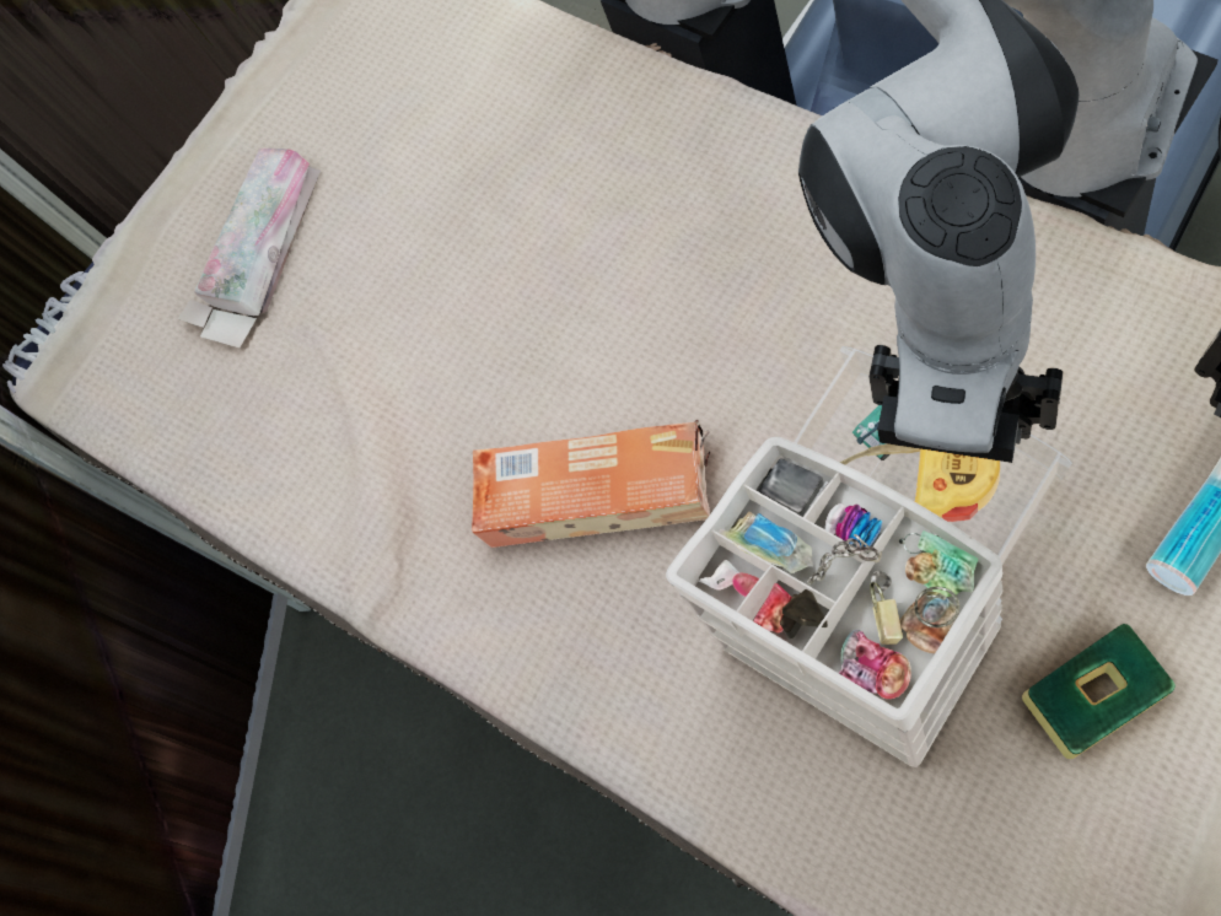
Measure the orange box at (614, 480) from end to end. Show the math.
Physical size ≈ 22.7 cm
Edge pixels: (473, 500), (704, 469)
Size in the image = sqrt((704 - 473)^2 + (500 - 469)^2) = 233 px
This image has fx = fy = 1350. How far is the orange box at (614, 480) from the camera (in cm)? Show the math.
Distance from the camera = focal length * physical size / size in the image = 1350 * 22.7 / 233 = 131.5 cm
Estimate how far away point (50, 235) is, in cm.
203.9
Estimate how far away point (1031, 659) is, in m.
1.20
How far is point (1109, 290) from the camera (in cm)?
132.0
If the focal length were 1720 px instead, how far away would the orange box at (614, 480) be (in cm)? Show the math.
Distance from the camera = focal length * physical size / size in the image = 1720 * 22.7 / 233 = 167.6 cm
